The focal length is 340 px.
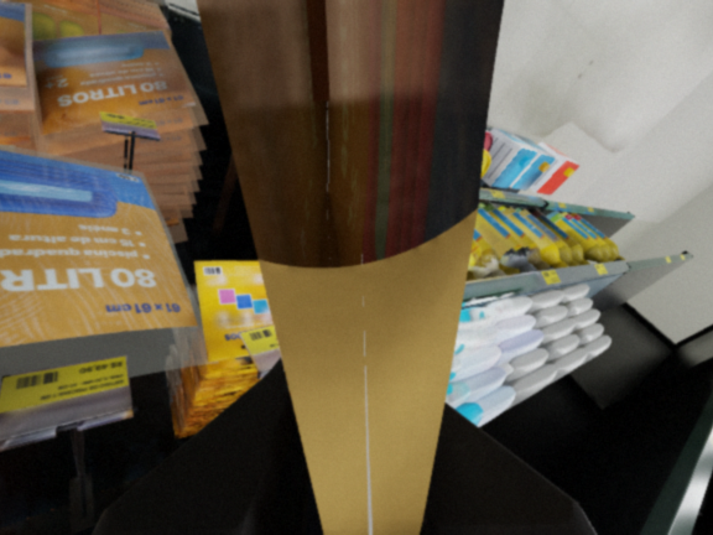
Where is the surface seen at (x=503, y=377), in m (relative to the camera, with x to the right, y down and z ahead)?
(0.241, 0.183, 0.587)

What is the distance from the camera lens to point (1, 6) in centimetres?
53.2

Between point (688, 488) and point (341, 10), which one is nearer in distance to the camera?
point (341, 10)

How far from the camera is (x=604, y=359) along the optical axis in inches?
66.42

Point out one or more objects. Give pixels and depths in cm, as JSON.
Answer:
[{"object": "price tag holder", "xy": [38, 409], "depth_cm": 21.3}]

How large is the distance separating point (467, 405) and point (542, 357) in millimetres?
331

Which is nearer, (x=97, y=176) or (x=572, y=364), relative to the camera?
(x=97, y=176)

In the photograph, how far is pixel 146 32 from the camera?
2.261ft

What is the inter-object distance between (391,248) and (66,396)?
10.83 inches

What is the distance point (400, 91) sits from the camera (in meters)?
0.07

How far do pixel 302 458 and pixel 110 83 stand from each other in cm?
75.4

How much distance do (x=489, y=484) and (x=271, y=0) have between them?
0.487 feet

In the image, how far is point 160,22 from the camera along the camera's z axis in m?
0.75

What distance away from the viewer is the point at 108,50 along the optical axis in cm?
62.1

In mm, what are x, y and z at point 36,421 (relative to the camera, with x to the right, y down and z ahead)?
(-214, 104, 206)

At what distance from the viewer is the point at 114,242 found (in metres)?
0.37

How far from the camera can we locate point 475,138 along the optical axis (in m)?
0.02

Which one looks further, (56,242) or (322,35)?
(56,242)
